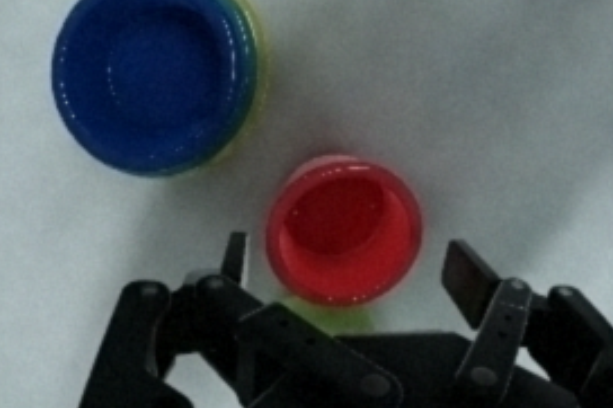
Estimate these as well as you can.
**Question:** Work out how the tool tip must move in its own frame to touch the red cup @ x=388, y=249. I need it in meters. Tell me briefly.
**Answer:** Go 0.024 meters right, 0.010 meters down and 0.013 meters forward.

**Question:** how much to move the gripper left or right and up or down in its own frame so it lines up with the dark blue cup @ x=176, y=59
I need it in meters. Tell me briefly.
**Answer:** It's 0.074 meters left and 0.077 meters up.

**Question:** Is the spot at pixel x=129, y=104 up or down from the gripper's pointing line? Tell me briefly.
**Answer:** Move up.

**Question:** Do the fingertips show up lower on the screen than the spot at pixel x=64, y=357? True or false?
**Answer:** False.

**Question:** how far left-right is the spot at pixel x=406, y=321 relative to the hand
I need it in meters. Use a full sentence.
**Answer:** Relative to the jaws, the side-to-side position of the spot at pixel x=406, y=321 is 0.052 meters right.

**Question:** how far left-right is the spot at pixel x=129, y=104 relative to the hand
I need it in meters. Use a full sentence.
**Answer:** Relative to the jaws, the side-to-side position of the spot at pixel x=129, y=104 is 0.097 meters left.

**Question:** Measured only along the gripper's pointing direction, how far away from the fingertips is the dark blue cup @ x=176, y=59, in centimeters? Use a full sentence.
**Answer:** Depth-wise, along the approach, the dark blue cup @ x=176, y=59 lies in front of the fingers by 2.3 centimeters.

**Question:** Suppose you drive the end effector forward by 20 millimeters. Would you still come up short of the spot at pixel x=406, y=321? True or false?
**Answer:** True

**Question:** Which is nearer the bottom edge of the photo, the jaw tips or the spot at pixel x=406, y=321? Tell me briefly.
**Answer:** The spot at pixel x=406, y=321 is closer to the bottom edge than the jaw tips.

